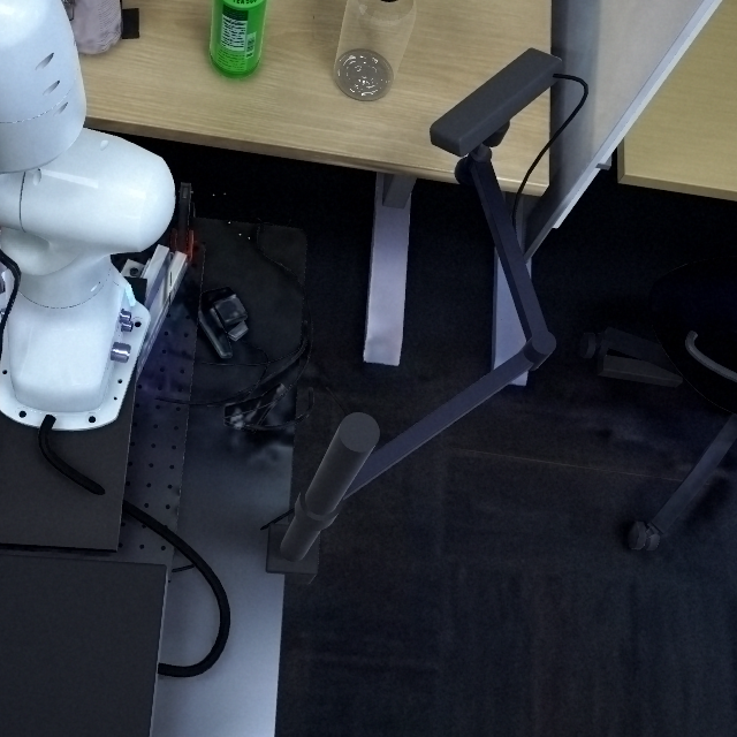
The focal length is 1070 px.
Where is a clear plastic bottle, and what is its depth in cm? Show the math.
Position in the image: (379, 59)
Edges: (338, 41), (404, 53)
Span in the image = √((404 − 338)² + (53 − 41)²) = 67 px
Physical span ≈ 8.6 cm
Distance = focal length × physical span ÷ span in the image = 1070 × 8.6 ÷ 67 = 137.3 cm
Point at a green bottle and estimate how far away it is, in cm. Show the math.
Position in the image: (242, 40)
Edges: (210, 37), (262, 40)
Span in the image = √((262 − 210)² + (40 − 37)²) = 52 px
Physical span ≈ 6.6 cm
Distance = focal length × physical span ÷ span in the image = 1070 × 6.6 ÷ 52 = 135.8 cm
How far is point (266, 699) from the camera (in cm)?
126.2
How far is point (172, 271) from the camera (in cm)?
137.7
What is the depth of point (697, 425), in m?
2.309
